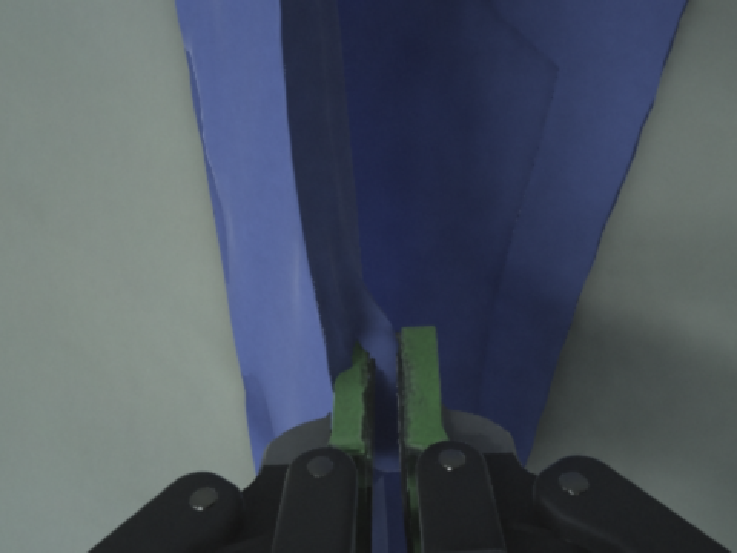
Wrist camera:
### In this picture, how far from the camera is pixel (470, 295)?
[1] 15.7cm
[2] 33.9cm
[2] 33.9cm

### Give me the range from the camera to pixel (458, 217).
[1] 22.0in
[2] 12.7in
[2] 12.7in

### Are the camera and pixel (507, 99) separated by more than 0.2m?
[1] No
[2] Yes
[2] Yes

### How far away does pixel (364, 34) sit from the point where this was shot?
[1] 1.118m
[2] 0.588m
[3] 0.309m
[3] 0.309m

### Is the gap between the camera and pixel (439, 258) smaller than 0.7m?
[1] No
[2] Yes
[2] Yes

